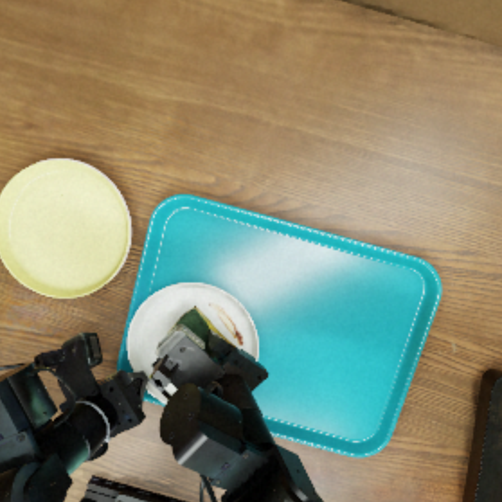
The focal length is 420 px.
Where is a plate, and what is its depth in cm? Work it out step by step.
Position in the image: (72, 211)
Endpoints: (12, 179), (111, 278)
Span in pixels = √((111 − 12)² + (278 − 179)²) = 140 px
Actual span ≈ 18.4 cm
Depth = focal length × actual span ÷ span in pixels = 420 × 18.4 ÷ 140 = 55.2 cm
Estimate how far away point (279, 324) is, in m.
0.595
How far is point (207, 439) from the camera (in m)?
0.355
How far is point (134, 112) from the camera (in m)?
0.560
